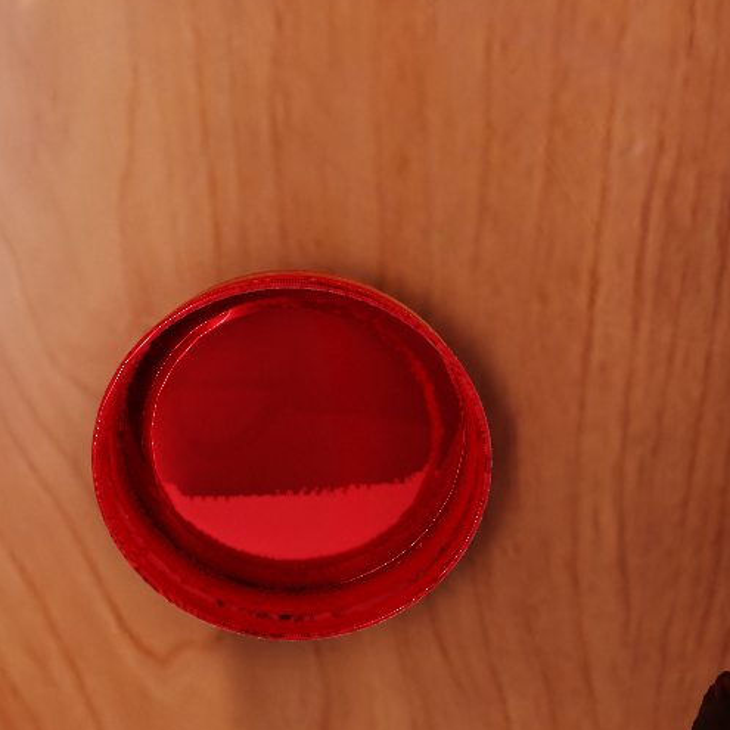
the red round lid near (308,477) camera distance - 15 centimeters
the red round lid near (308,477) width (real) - 7 centimeters
